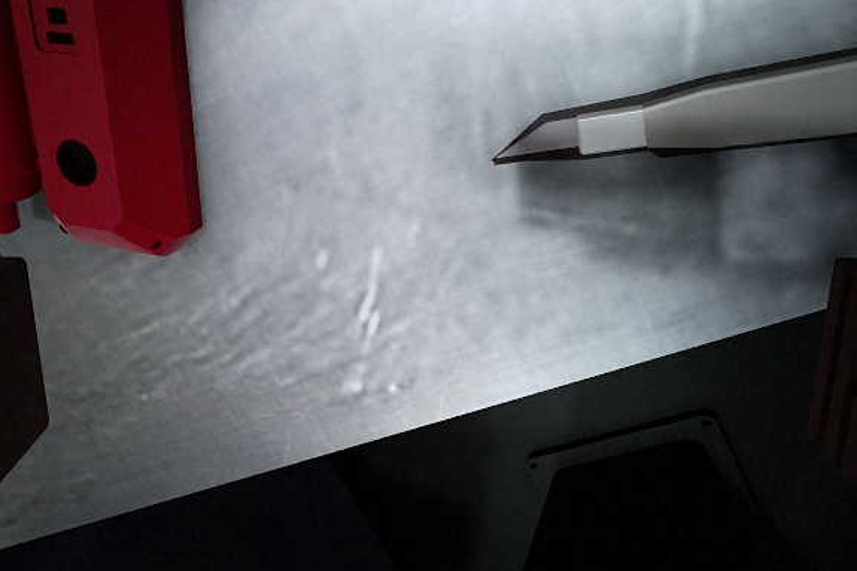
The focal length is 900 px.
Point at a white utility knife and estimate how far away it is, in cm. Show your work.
Pixel: (763, 91)
Endpoints: (671, 85), (682, 154)
Apparent size = sqrt((682 - 671)^2 + (154 - 85)^2) = 70 px
True size ≈ 1.4 cm
Depth = focal length * true size / apparent size = 900 * 1.4 / 70 = 18.0 cm
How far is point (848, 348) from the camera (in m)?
0.086
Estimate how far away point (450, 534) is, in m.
0.908
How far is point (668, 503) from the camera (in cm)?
68.4
